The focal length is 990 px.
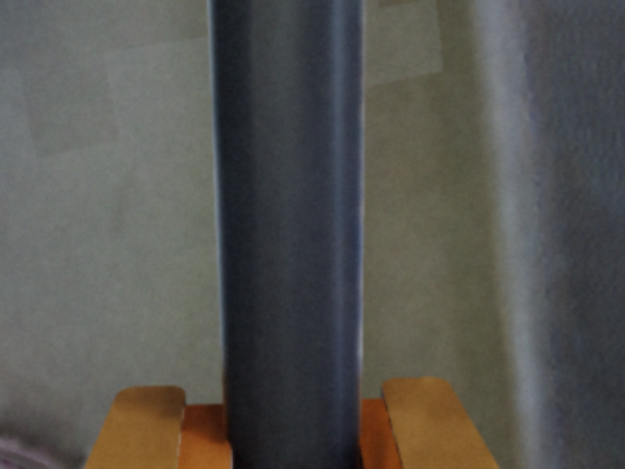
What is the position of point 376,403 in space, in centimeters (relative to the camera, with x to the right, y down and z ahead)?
(0.4, 1.1, 6.2)

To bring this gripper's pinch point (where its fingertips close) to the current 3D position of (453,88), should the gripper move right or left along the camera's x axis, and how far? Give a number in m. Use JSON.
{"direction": "right", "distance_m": 0.034}

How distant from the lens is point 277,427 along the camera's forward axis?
0.182ft

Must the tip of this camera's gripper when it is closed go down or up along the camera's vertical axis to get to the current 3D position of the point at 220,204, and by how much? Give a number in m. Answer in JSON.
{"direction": "up", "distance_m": 0.018}

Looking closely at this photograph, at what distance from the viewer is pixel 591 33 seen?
0.717 feet

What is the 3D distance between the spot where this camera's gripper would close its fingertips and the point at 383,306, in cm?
15.9

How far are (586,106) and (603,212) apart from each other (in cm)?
2.5

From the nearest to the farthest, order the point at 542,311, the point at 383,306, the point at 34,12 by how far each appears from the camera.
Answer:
the point at 34,12, the point at 383,306, the point at 542,311

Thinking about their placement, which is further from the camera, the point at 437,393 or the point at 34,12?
the point at 34,12

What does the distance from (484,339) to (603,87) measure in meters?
0.066

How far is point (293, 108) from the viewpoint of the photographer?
50mm

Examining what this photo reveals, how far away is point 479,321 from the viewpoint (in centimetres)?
24.0

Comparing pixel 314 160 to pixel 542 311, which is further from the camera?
pixel 542 311

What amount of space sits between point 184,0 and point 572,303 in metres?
0.120

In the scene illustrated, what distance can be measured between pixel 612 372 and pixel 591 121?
2.38 inches

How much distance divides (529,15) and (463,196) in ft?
0.145

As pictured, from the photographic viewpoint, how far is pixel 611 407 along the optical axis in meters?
0.241

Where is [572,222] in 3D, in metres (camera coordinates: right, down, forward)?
(0.062, -0.003, 0.236)

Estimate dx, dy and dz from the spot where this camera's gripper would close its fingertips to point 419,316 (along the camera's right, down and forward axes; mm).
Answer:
(26, 3, 165)

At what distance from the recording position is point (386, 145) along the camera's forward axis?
0.716 feet

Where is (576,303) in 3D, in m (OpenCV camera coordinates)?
(0.064, 0.017, 0.241)

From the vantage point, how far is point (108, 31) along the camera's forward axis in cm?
17.9

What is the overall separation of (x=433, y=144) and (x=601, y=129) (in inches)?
1.47

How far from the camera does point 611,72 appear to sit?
0.217m

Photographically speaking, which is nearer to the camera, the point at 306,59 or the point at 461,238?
the point at 306,59

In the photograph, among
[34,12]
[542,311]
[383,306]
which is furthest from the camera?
[542,311]

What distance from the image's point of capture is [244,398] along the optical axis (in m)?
0.055
